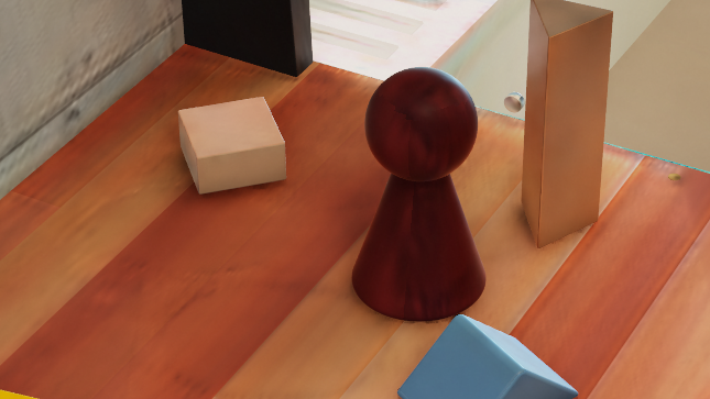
From where the picture was taken, point <164, 320> is about 57.9 cm away.
The camera sees the small wood block at <218, 139> at a depth of 62.8 cm.
The camera is separated from the blue block at <494, 359> by 53.6 cm.
The estimated depth of the elongated wooden block at <560, 166> from the camera is 59.1 cm.
Along the camera's viewing axis, point <568, 345> is 56.8 cm out.
